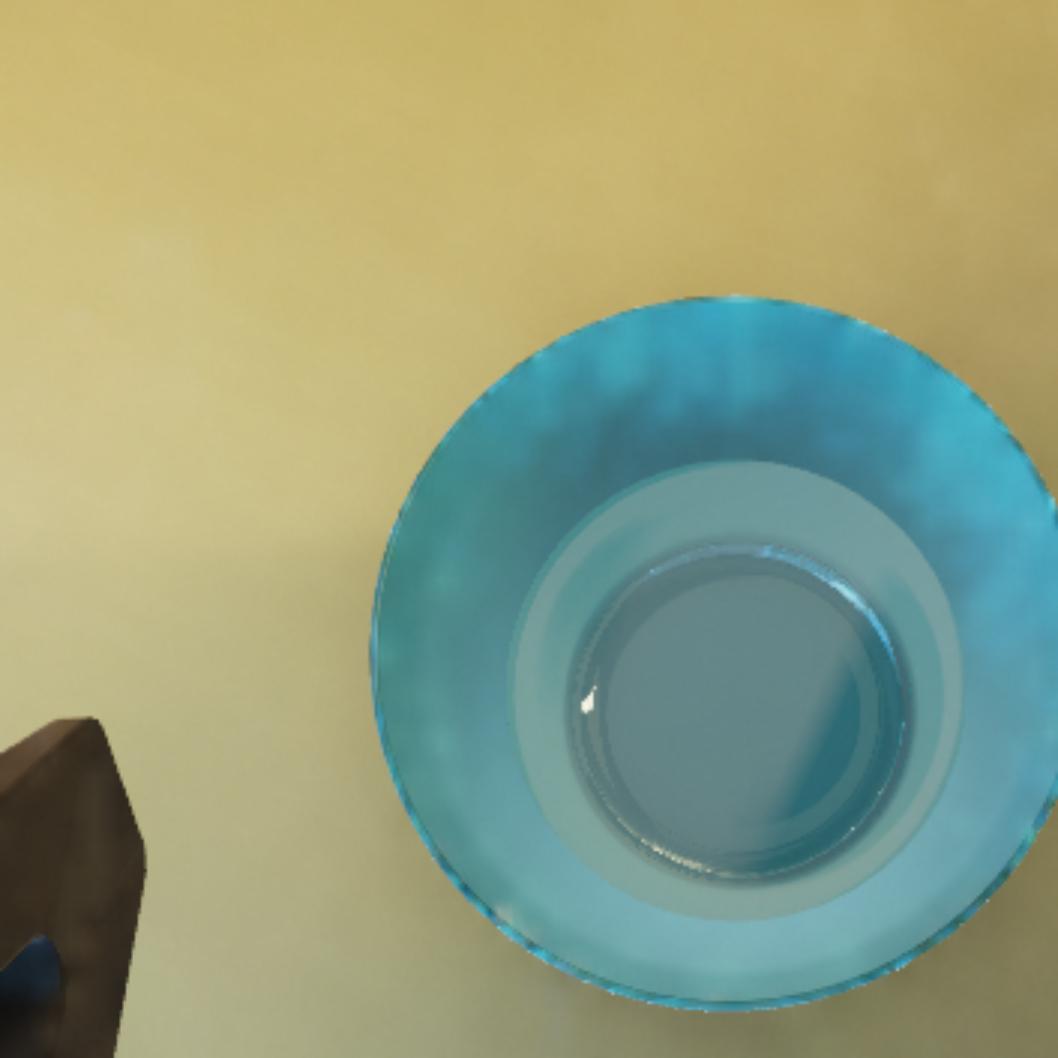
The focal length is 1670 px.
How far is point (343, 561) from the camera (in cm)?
26.4
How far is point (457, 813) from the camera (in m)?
0.183
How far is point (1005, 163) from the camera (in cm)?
27.6
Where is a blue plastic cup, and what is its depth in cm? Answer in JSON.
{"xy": [765, 606], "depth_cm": 22.1}
